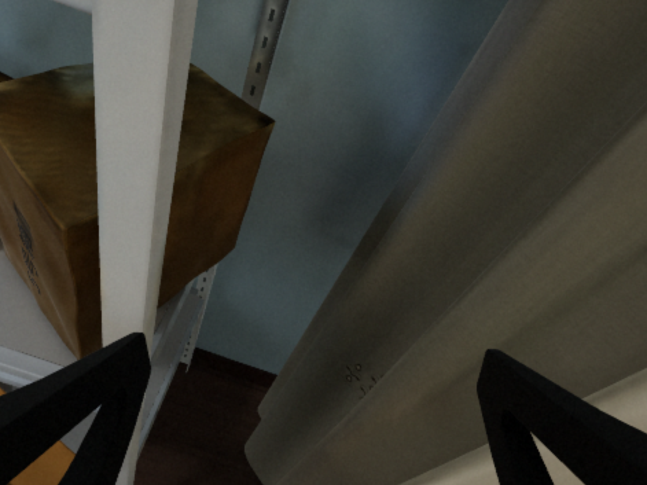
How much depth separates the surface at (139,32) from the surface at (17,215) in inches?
9.1 in.
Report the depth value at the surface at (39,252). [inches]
16.3 in.
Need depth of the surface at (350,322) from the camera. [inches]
27.5 in.
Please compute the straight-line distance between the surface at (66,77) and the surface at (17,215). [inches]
6.4 in.
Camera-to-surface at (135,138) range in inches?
8.9 in.
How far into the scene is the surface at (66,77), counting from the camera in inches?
17.8 in.
